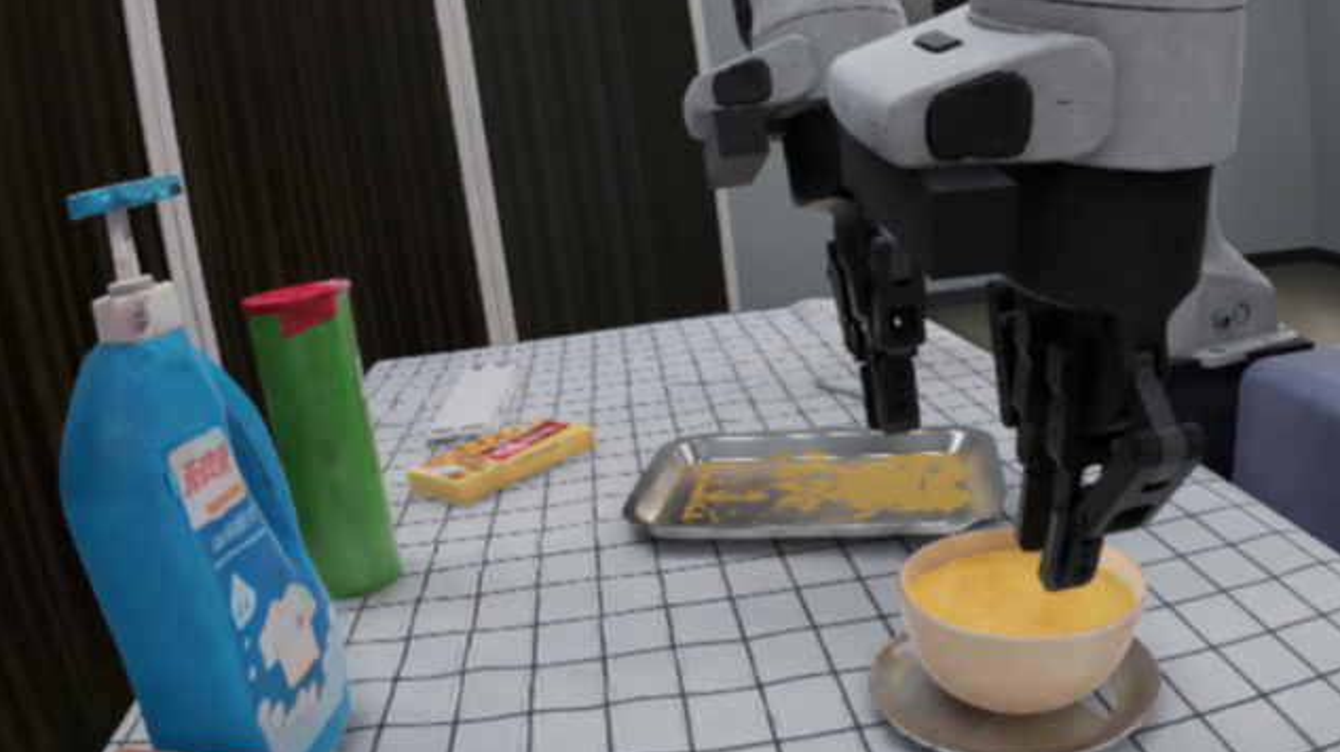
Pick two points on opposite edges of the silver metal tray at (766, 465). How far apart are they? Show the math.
Real span ≈ 26.0 cm
Edges: (634, 485), (1003, 478)
Span in the image = √((1003 − 634)² + (485 − 478)²) = 369 px
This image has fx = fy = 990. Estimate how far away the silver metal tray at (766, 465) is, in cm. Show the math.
Distance from the camera = focal length × real span ÷ span in the image = 990 × 26.0 ÷ 369 = 69.8 cm
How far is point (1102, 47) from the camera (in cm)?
22.2
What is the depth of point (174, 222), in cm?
114.0
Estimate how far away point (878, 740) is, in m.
0.409
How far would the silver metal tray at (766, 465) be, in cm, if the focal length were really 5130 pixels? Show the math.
Distance from the camera = focal length × real span ÷ span in the image = 5130 × 26.0 ÷ 369 = 361.5 cm
